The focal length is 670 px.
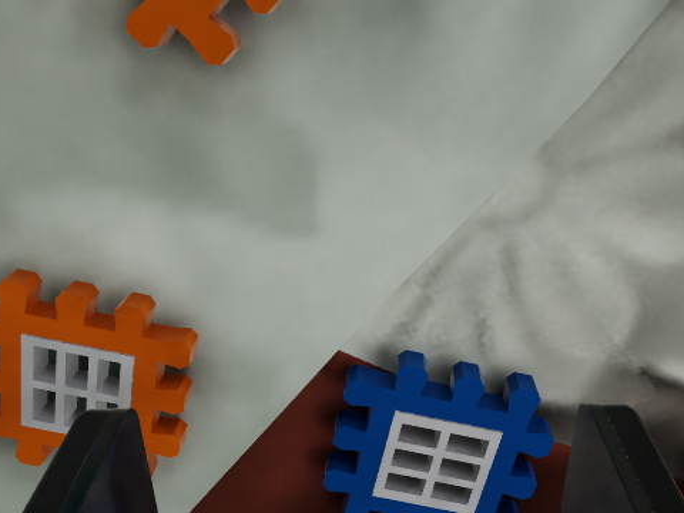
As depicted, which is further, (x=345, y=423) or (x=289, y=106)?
(x=345, y=423)

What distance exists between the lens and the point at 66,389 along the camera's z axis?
0.493 ft

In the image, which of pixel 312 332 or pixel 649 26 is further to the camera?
pixel 312 332

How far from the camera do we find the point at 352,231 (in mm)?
138

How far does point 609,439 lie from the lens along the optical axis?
0.237 feet

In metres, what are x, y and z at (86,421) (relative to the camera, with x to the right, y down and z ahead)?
(-0.030, 0.019, 0.078)

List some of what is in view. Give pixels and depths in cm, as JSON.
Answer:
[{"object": "orange block", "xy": [141, 384], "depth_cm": 14.9}, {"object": "blue block", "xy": [465, 452], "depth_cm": 15.0}]

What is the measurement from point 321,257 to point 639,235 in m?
0.065

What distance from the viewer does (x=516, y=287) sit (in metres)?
0.140

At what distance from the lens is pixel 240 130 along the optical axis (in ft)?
0.430

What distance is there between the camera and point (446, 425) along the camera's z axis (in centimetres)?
14.6

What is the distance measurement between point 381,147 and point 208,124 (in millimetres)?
34

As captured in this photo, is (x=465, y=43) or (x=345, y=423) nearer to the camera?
(x=465, y=43)

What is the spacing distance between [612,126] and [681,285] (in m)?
0.038

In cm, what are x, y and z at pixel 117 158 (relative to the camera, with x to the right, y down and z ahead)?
(-4.5, -2.0, 13.5)

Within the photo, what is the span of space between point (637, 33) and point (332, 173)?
0.062m

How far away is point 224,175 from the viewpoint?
135 millimetres

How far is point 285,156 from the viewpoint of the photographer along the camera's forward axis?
132 mm
